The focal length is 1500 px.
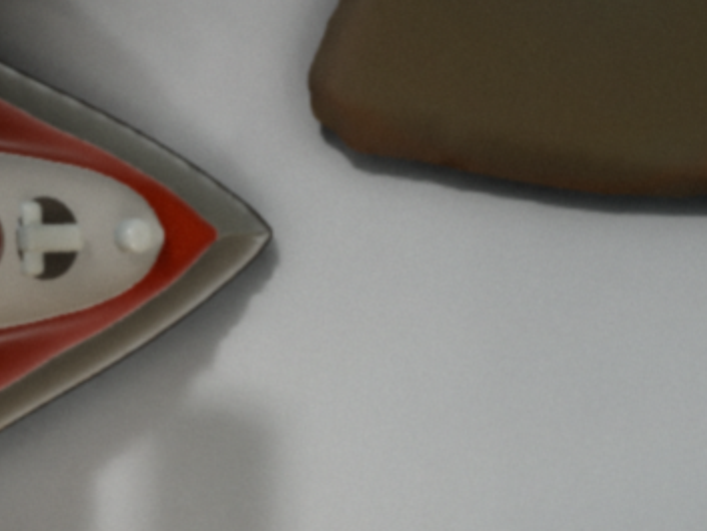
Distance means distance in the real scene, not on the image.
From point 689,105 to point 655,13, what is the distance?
0.022m

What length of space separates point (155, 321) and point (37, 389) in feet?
0.091

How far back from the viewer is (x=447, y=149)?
329mm

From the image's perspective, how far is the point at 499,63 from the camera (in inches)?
12.93

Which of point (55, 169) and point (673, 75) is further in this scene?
point (673, 75)

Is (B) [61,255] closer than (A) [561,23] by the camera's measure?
Yes

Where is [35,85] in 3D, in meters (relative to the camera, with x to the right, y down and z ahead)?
(-0.066, -0.038, 0.315)

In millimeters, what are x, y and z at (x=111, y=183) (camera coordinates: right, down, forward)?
(-46, -16, 288)

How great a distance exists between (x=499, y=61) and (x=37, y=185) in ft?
0.357

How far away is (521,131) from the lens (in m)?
0.329

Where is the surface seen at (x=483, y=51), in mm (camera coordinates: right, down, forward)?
(29, -47, 328)

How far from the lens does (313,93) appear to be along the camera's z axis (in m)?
0.327

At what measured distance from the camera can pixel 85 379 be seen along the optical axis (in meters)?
0.323

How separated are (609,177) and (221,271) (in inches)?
3.54

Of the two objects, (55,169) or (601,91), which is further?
(601,91)

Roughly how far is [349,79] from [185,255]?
0.179 feet

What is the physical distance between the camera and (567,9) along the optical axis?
331mm

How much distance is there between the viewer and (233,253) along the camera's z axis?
317mm

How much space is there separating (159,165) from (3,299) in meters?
0.057

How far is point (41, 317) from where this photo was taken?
27.8 cm

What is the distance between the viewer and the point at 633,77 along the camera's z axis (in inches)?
13.14
